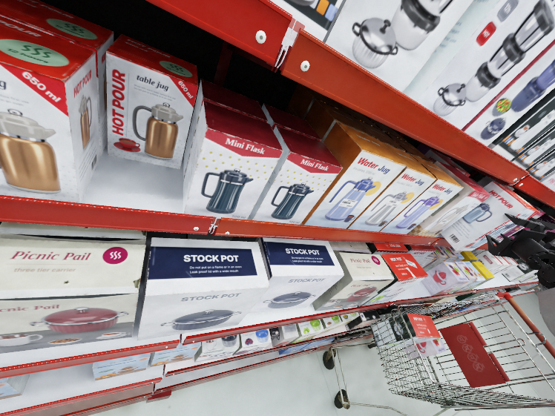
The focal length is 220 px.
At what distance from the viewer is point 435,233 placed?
834 mm

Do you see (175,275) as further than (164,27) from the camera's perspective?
No

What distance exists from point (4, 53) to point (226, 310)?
1.751 ft

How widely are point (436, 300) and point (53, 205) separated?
6.462 ft

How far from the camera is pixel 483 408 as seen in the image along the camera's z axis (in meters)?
1.059

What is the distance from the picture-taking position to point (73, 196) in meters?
0.343

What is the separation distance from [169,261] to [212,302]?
130 millimetres

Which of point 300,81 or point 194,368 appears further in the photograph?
point 194,368

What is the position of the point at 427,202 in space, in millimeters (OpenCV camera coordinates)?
(451, -18, 662)

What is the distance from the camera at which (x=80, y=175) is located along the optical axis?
0.338 m

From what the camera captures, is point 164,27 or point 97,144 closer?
point 97,144

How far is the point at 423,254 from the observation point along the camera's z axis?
1.069m

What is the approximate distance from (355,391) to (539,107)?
5.532ft

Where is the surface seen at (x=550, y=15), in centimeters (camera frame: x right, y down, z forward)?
(40.9, -28.7, 32.7)

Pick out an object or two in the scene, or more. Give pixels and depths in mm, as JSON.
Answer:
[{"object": "kitchenware box", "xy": [484, 121], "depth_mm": 455}, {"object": "wire shopping cart", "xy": [478, 360], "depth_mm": 1118}, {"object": "water jug box", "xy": [372, 217], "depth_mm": 638}]

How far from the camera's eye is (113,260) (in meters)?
0.411

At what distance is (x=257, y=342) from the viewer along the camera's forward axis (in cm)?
83.3

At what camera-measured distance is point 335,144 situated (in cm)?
50.3
